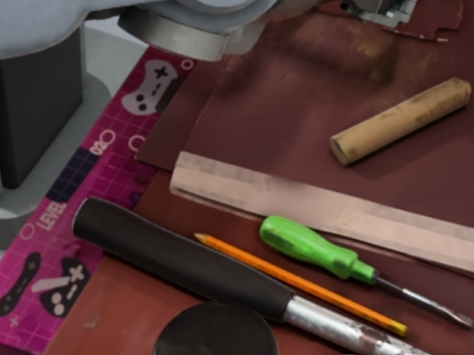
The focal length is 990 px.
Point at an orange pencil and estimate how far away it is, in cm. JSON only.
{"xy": [374, 318], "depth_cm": 66.4}
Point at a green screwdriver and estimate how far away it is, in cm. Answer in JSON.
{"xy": [275, 236], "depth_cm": 68.6}
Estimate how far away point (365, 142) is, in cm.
73.3
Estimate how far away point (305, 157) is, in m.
0.75
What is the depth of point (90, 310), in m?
0.66
